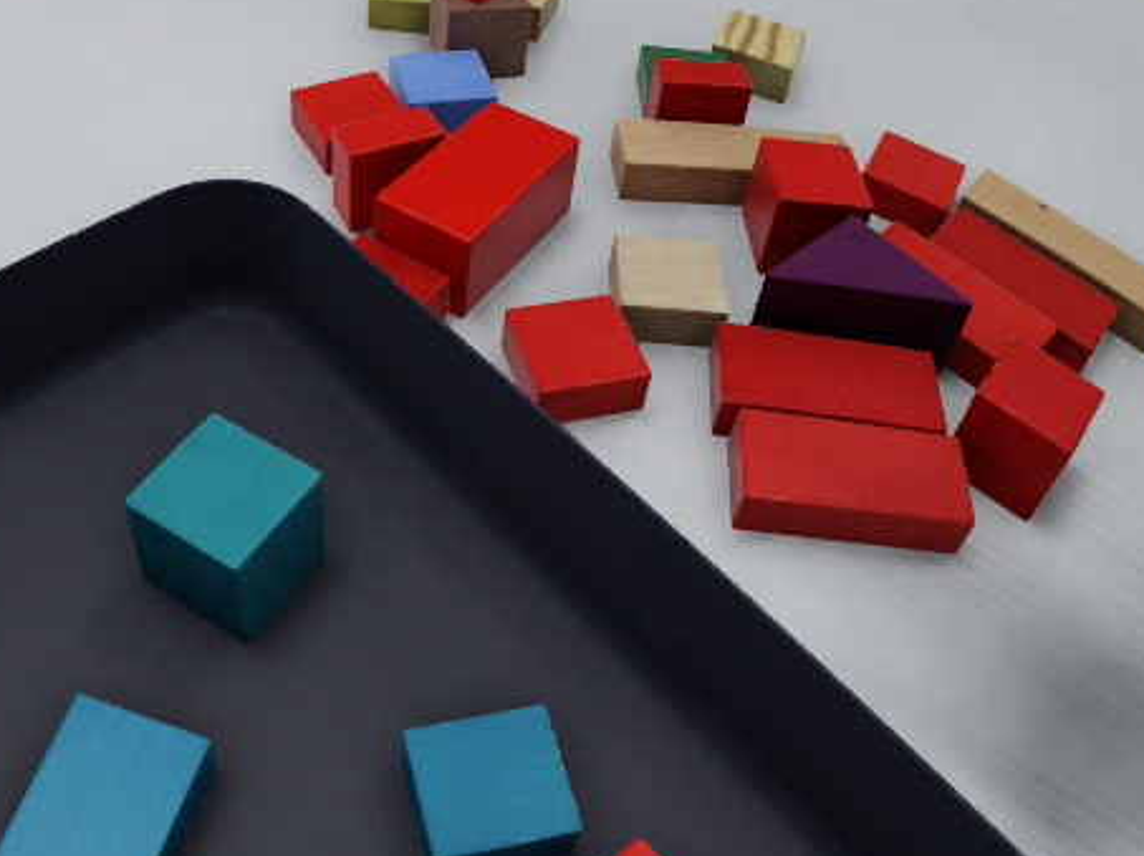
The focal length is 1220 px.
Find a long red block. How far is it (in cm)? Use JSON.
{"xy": [501, 185], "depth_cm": 31.6}
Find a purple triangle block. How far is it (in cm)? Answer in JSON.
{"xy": [806, 291], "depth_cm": 30.0}
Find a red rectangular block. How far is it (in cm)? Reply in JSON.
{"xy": [811, 374], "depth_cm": 29.7}
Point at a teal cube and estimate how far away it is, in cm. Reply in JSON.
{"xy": [223, 496], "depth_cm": 24.5}
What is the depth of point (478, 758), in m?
0.228
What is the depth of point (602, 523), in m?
0.250
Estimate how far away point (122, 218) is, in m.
0.289
